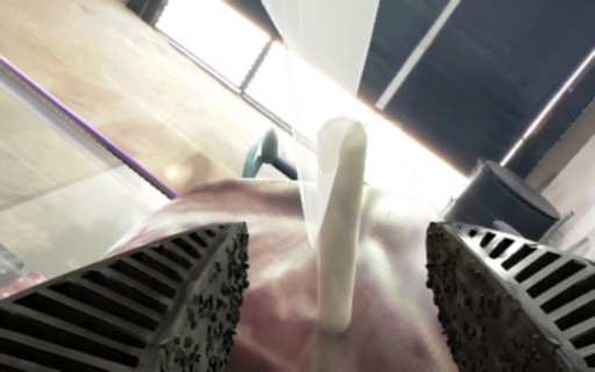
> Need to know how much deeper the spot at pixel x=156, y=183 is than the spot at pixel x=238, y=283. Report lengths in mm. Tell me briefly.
210 mm farther.
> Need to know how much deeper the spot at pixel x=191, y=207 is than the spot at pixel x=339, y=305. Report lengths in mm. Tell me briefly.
49 mm farther.
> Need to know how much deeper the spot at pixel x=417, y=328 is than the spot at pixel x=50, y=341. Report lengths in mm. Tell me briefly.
59 mm farther.
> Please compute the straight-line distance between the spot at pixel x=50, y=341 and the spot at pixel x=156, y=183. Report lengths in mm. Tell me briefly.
241 mm
